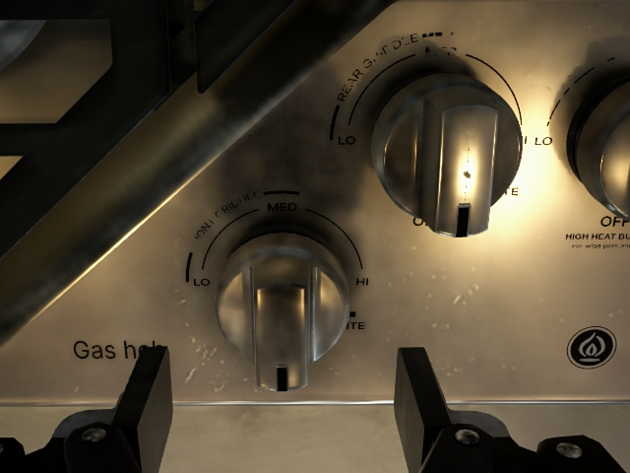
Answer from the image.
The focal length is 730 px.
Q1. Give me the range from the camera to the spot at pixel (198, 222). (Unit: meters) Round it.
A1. roughly 0.24m

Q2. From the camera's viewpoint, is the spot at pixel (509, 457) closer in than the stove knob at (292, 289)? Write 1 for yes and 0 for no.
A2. 1

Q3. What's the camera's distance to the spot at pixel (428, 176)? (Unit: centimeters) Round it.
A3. roughly 20cm

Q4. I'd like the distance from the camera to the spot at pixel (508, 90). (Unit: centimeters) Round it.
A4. roughly 23cm

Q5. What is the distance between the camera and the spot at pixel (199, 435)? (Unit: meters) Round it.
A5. roughly 0.28m

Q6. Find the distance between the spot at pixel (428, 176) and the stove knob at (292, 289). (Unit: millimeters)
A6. roughly 49mm

